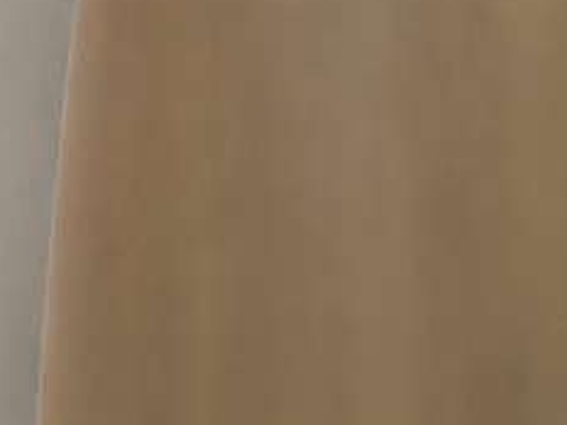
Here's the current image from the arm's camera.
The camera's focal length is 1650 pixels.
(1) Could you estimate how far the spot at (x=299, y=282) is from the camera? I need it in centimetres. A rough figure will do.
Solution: 8 cm
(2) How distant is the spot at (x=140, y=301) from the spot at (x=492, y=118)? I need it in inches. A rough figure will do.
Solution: 1 in
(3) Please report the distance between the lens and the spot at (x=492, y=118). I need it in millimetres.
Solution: 81 mm
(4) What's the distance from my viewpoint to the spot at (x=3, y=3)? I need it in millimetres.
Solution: 155 mm
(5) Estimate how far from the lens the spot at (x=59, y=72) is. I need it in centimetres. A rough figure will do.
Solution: 15 cm
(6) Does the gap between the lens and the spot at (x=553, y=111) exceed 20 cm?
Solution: no
